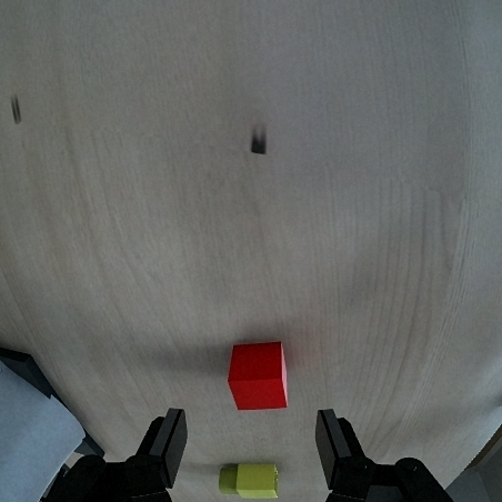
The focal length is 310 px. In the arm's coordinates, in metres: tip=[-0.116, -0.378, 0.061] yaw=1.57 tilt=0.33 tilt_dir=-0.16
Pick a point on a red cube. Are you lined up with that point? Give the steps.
Red cube: pixel (267, 384)
Going straight down, the gripper lands at: (254, 384)
Offset right in the image ≈ 0.007 m
Offset up in the image ≈ 0.001 m
Image right, in the arm's axes = (cos(yaw), sin(yaw)) = (cos(1.57), sin(1.57)) = (0.001, 1.000)
Image up, in the arm's axes = (-sin(yaw), cos(yaw)) = (-1.000, 0.001)
Move = offset right · image right + offset up · image up = 0.007 · (0.001, 1.000) + 0.001 · (-1.000, 0.001) = (-0.001, 0.007) m
Target = tip + move = (-0.116, -0.378) + (-0.001, 0.007) = (-0.117, -0.371) m
Length of the move = √((-0.001)² + 0.007²) = 0.007 m
Lined up (within 0.02 m)? 0.007 < 0.02, so yes
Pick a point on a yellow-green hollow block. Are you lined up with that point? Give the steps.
Yellow-green hollow block: pixel (232, 478)
Going straight down, the gripper lands at: (254, 384)
Offset right in the image ≈ -0.024 m
Offset up in the image ≈ -0.185 m
Image right, in the arm's axes = (cos(yaw), sin(yaw)) = (cos(1.57), sin(1.57)) = (0.001, 1.000)
Image up, in the arm's axes = (-sin(yaw), cos(yaw)) = (-1.000, 0.001)
Move = offset right · image right + offset up · image up = -0.024 · (0.001, 1.000) + (-0.185) · (-1.000, 0.001) = (0.185, -0.024) m
Target = tip + move = (-0.116, -0.378) + (0.185, -0.024) = (0.069, -0.402) m
Length of the move = √(0.185² + (-0.024)²) = 0.187 m
Lined up (within 0.02 m)? 0.187 ≥ 0.02, so no
